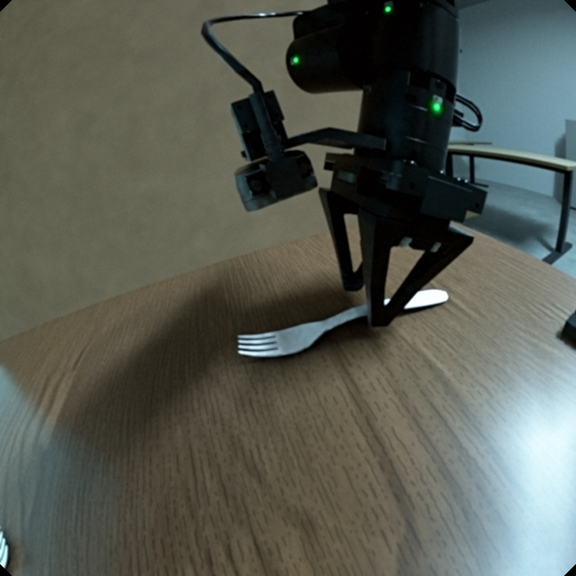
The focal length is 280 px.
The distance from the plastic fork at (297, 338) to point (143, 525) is 151 millimetres.
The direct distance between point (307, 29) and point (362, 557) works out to 309 millimetres.
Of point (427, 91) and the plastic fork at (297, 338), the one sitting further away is the plastic fork at (297, 338).
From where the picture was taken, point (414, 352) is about 157 millimetres away.
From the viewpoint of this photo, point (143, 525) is 84 millimetres away.
